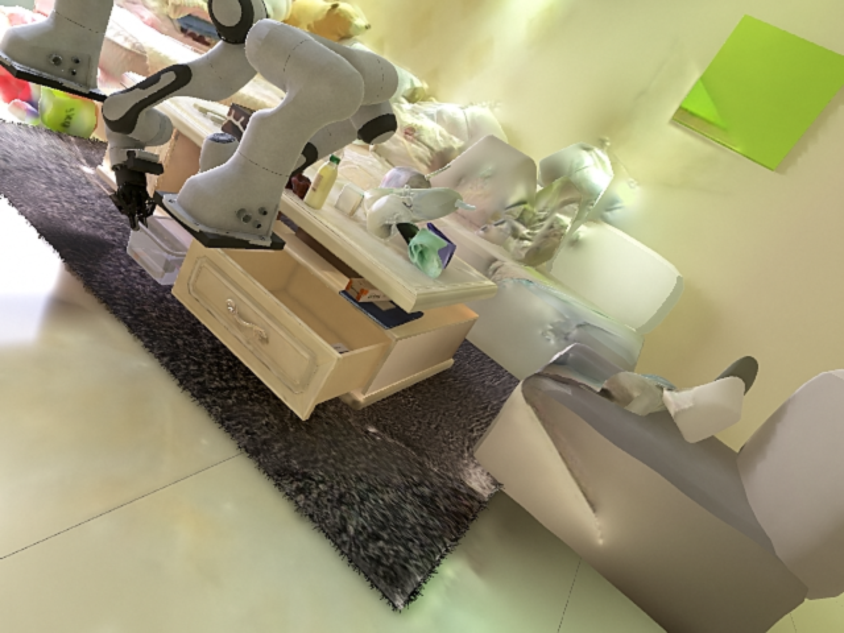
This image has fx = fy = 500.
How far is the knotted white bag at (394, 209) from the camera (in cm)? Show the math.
True span ~ 17.2 cm
Edge pixels: (372, 232), (410, 194)
Apparent span = sqrt((410 - 372)**2 + (232 - 194)**2) = 54 px
Distance = focal length * true span / apparent span = 500 * 17.2 / 54 = 159.3 cm
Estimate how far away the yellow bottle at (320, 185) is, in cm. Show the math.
True span ~ 14.3 cm
Edge pixels: (310, 206), (333, 162)
Apparent span = sqrt((333 - 310)**2 + (206 - 162)**2) = 50 px
Distance = focal length * true span / apparent span = 500 * 14.3 / 50 = 143.0 cm
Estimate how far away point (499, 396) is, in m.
2.15
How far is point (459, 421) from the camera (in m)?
1.78
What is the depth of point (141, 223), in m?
1.39
